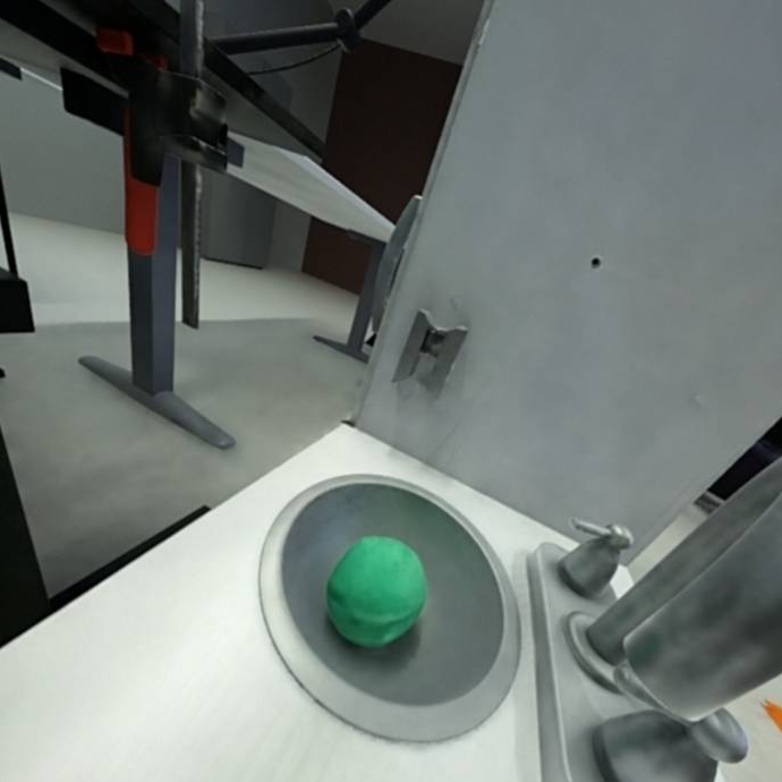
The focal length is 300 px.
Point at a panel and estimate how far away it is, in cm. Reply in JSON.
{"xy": [383, 306], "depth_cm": 30.2}
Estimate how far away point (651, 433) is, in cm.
23.3
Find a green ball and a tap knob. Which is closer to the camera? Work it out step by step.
Green ball: at (357, 594), depth: about 17.6 cm
Tap knob: at (635, 765), depth: about 11.2 cm
Depths: 11.2 < 17.6
Closer to the camera: tap knob
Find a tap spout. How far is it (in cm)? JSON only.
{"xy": [749, 606], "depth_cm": 6.5}
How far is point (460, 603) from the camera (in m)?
0.22
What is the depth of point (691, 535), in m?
0.14
